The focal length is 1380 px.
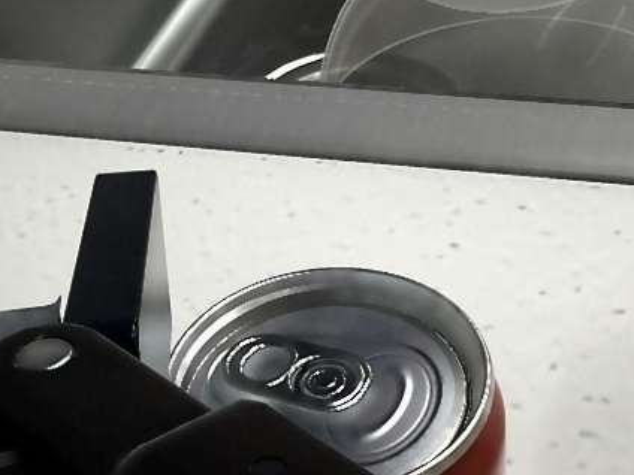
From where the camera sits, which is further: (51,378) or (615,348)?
(615,348)

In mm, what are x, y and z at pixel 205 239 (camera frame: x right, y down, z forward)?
(-34, 1, 427)

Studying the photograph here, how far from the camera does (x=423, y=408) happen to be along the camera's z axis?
0.220 m

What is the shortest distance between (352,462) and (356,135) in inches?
14.31

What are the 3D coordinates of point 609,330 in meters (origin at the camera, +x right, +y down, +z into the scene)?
(0.079, 0.025, 0.378)

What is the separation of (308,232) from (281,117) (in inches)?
2.26

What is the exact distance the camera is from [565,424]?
353mm

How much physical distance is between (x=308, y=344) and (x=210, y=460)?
136mm

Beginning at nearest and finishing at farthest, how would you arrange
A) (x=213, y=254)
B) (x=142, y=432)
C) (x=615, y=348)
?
1. (x=142, y=432)
2. (x=615, y=348)
3. (x=213, y=254)

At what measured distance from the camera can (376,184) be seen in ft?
1.448

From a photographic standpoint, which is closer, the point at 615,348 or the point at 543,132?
the point at 615,348

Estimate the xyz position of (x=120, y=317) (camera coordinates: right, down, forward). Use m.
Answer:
(-0.018, 0.007, 0.125)

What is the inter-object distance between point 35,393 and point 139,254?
0.029 m

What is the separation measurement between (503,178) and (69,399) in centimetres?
33.9

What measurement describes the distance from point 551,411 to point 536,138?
0.378 ft

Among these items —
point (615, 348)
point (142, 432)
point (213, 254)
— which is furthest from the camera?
point (213, 254)

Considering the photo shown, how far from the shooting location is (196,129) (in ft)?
1.534

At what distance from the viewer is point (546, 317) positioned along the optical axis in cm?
38.5

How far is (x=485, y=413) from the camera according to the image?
214 mm

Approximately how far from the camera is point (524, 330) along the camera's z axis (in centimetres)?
38.2

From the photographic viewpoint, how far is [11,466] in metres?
0.112

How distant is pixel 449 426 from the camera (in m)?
0.217
